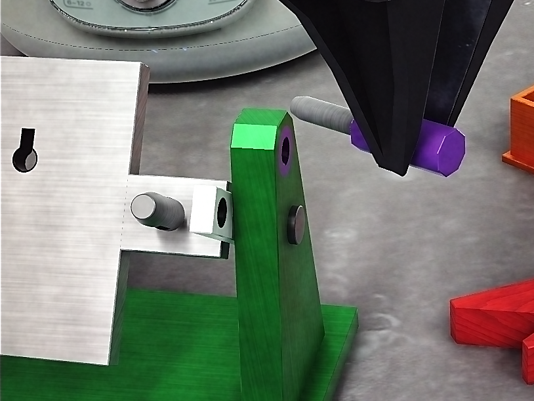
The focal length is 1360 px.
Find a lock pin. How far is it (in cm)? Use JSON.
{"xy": [431, 149], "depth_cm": 40.2}
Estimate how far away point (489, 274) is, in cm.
60.1
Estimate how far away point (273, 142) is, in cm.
46.2
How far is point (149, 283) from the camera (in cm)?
61.0
